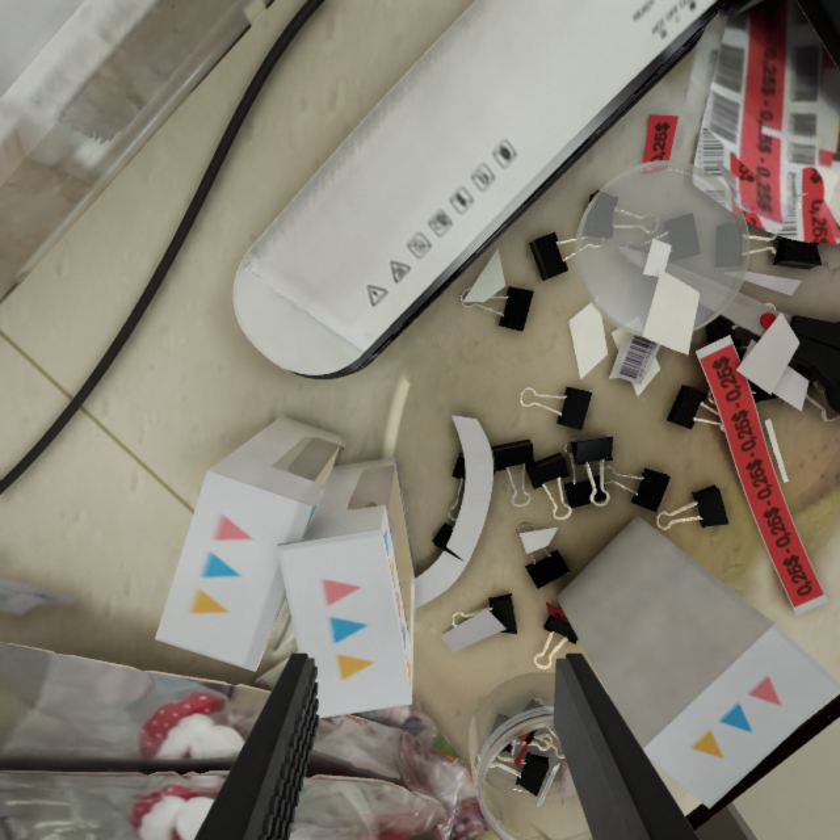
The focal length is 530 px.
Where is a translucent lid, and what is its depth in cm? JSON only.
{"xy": [705, 246], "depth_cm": 32.1}
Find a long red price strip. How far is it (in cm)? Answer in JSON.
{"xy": [790, 572], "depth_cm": 36.4}
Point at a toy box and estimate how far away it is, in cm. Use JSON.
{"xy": [372, 624], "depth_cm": 22.2}
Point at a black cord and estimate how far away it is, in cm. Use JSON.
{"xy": [37, 448], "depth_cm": 34.4}
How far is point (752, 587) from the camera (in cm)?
36.9
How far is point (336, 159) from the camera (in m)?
0.264
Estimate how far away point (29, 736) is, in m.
0.333
